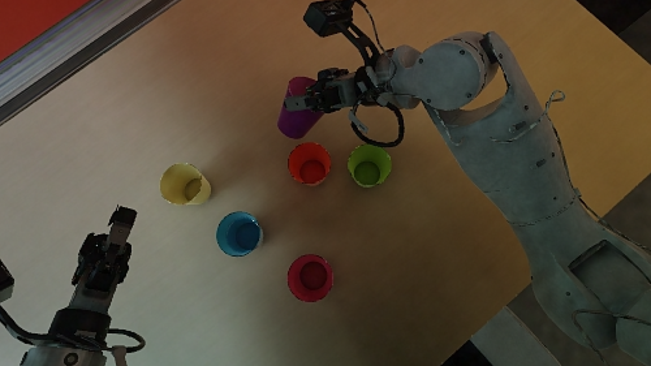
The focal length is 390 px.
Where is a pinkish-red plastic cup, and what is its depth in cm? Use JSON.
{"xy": [310, 276], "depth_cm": 70.5}
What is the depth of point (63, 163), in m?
0.777
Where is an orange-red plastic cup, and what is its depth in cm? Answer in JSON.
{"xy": [306, 166], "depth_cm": 75.3}
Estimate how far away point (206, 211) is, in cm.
74.3
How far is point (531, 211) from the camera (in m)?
0.440
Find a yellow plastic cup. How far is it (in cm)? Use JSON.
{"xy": [189, 188], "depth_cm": 75.2}
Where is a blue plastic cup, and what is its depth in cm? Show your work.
Pixel: (235, 237)
Edge pixels: (222, 250), (255, 218)
Size in pixels = √((255 − 222)² + (250 − 218)²) = 46 px
Actual size ≈ 7.7 cm
Distance = focal length × actual size ÷ size in pixels = 390 × 7.7 ÷ 46 = 65.3 cm
